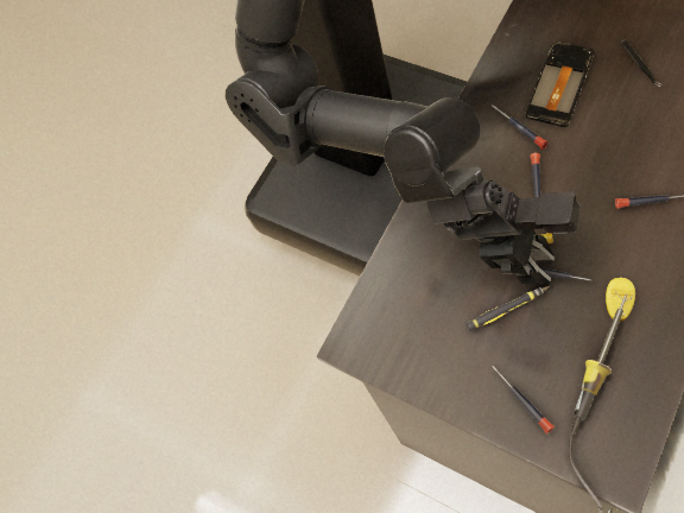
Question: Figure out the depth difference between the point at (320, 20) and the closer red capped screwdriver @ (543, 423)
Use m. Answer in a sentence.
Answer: Behind the red capped screwdriver @ (543, 423), at a greater camera distance, sits the point at (320, 20), by 0.35 m.

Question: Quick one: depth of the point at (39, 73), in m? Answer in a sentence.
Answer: The camera's distance to the point at (39, 73) comes out to 2.53 m.

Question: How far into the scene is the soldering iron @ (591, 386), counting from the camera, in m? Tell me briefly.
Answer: The soldering iron @ (591, 386) sits 1.04 m from the camera.

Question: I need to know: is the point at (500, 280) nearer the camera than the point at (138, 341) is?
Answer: Yes

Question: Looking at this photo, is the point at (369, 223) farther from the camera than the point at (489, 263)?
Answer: Yes

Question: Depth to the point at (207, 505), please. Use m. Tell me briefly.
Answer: The depth at the point at (207, 505) is 1.85 m.

